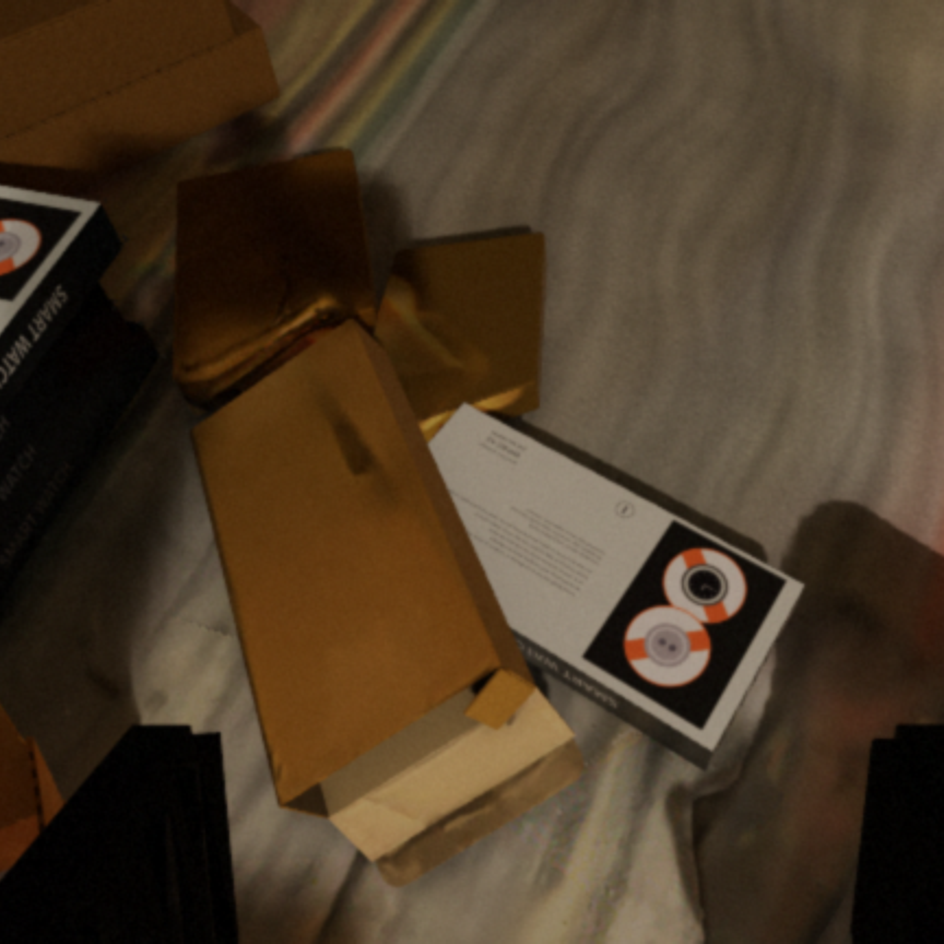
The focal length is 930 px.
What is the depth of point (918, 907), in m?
0.089
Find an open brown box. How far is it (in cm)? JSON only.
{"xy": [394, 680], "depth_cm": 36.7}
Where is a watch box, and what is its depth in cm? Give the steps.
Pixel: (695, 623)
Opposite edges: (536, 666), (630, 491)
Span in pixels = √((630 − 536)² + (666 − 491)²) = 199 px
True span ≈ 9.8 cm
Distance from the camera = focal length × true span ÷ span in pixels = 930 × 9.8 ÷ 199 = 45.8 cm
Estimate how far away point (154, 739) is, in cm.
10.0
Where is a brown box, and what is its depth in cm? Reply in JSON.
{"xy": [143, 123], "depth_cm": 63.5}
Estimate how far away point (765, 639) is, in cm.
42.4
